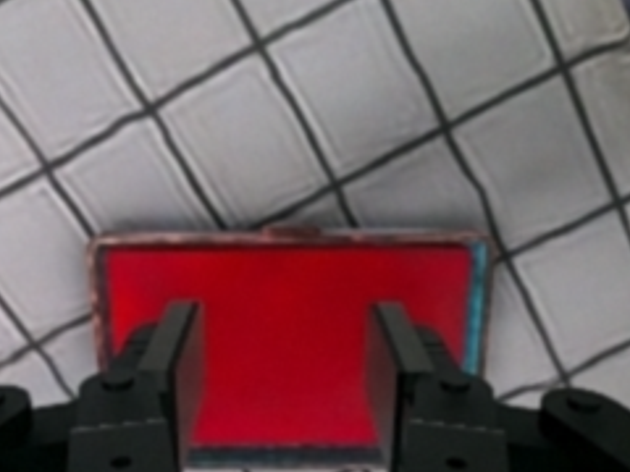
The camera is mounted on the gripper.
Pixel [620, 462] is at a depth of 9.3 centimeters.
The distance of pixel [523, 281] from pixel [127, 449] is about 17.9 centimeters.
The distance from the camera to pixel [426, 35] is 21.4 centimeters.
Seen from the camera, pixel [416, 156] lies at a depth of 22.4 centimeters.
